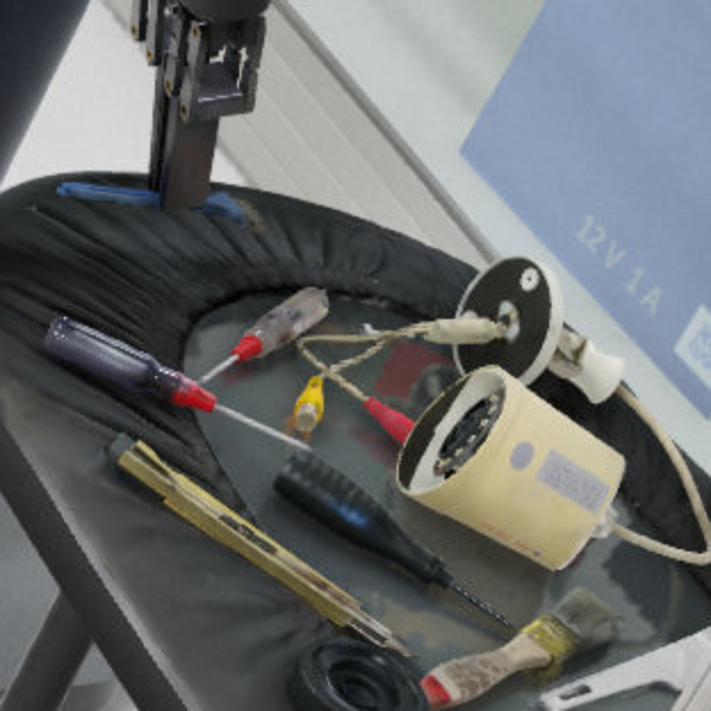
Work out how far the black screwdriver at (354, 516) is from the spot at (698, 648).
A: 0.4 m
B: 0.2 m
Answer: B
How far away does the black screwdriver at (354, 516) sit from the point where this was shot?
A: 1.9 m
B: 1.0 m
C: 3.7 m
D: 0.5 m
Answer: A
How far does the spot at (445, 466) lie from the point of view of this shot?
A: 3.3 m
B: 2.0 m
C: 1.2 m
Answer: B
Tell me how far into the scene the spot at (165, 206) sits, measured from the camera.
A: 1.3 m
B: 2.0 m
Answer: B
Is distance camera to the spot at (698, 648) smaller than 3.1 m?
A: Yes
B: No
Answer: A
